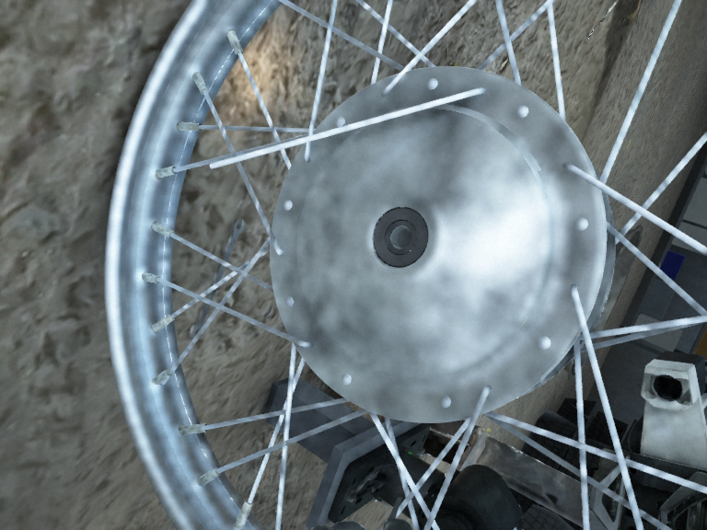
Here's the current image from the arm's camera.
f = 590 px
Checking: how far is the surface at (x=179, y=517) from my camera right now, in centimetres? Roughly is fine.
38 centimetres.
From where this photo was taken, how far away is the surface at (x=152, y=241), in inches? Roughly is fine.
18 inches.
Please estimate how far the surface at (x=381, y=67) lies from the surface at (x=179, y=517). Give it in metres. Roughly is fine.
0.51 metres.
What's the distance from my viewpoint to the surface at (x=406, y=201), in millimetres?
313 millimetres.
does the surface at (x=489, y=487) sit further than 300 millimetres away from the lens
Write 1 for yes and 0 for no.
1
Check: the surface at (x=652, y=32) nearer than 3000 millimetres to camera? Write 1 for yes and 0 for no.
1
